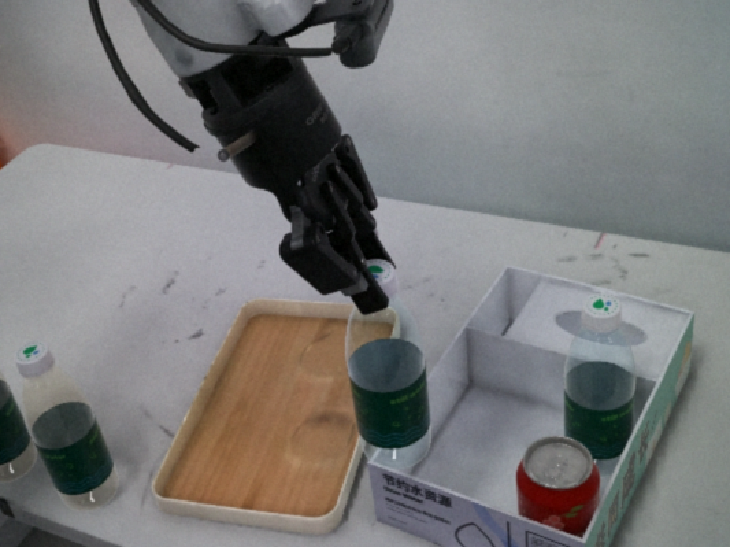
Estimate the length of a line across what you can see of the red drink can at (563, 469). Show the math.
True size ≈ 7.2 cm
Edge pixels: (543, 524), (575, 440)
Size in pixels = √((575 − 543)² + (524 − 440)²) = 90 px
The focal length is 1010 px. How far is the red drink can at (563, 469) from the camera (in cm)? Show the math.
Depth = focal length × true size / size in pixels = 1010 × 7.2 / 90 = 80.8 cm
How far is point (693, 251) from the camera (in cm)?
116.3
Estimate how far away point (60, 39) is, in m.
1.648
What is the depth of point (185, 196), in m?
1.412
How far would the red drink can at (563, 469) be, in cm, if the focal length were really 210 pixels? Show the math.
Depth = focal length × true size / size in pixels = 210 × 7.2 / 90 = 16.8 cm
